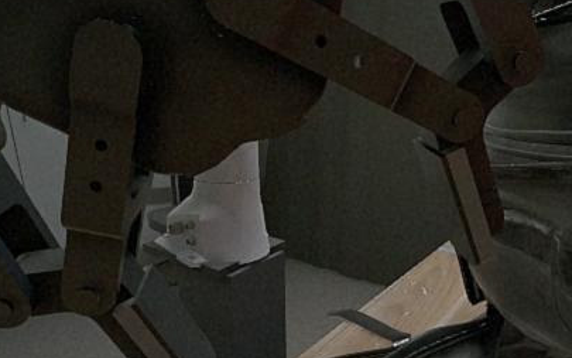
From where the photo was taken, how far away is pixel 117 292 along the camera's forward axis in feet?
0.38

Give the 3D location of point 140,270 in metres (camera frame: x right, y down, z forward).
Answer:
(-0.040, 0.027, 0.131)

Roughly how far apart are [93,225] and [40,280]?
1.07 inches

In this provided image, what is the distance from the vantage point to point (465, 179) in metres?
0.11

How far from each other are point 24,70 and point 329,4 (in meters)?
0.06

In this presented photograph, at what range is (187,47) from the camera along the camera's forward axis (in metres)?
0.10

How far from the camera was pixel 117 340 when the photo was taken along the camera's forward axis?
12.4cm

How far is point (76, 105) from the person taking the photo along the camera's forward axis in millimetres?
96

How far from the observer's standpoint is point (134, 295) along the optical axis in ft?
0.40

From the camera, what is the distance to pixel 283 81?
0.339 feet

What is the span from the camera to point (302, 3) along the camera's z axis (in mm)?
93

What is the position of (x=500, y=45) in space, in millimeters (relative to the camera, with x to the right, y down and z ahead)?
(51, -31, 103)

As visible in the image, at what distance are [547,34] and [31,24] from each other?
0.27 m

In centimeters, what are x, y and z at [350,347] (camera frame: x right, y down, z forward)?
(8.3, 21.1, 53.5)

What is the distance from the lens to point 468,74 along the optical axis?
109 millimetres

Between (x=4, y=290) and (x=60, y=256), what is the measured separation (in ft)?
0.05

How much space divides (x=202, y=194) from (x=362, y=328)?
14.13 inches
